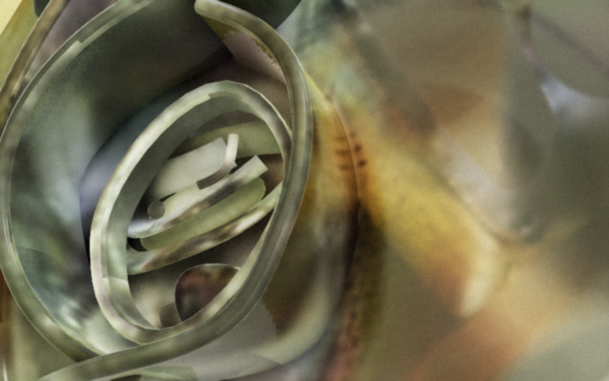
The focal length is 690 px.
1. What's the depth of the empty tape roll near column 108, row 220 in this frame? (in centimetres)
19.9
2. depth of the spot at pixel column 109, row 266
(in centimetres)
19.8
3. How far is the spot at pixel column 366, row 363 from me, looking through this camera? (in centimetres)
18.9
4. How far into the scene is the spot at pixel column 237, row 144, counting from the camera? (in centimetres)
21.0
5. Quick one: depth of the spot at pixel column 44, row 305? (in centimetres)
19.1
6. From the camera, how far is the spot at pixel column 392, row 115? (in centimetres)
21.0
